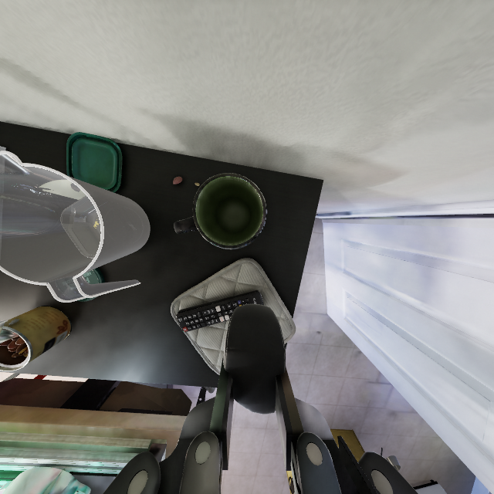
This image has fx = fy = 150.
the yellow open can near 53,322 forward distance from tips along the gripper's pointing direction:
6.7 in
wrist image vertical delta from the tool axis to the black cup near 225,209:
4.7 in up
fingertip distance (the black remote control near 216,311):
7.6 in
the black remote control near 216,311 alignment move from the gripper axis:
2.4 in left / 2.7 in down
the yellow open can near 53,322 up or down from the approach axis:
down
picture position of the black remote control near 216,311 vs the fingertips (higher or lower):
higher
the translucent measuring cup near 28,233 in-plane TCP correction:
11.4 in left / 3.2 in up
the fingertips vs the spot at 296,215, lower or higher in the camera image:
lower
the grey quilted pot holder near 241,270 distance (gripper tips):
7.6 in
